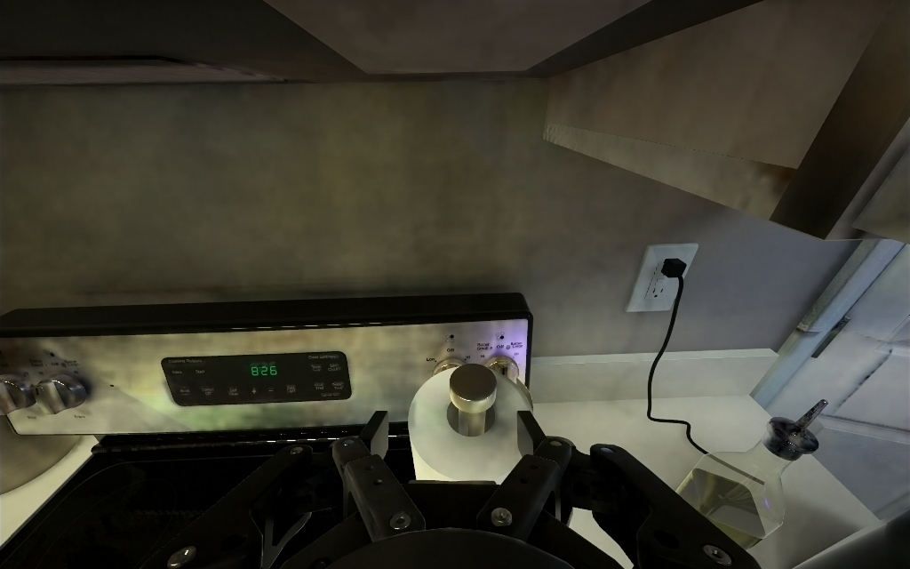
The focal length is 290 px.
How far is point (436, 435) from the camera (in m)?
0.23
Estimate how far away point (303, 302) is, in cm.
42.1
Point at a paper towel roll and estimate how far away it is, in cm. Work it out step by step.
Position in the image: (469, 386)
Edge pixels: (451, 400), (494, 400)
Span in the image = 494 - 451 = 43 px
Physical span ~ 3.2 cm
Depth = focal length * physical span / span in the image = 290 * 3.2 / 43 = 21.6 cm
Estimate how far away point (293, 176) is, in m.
0.38
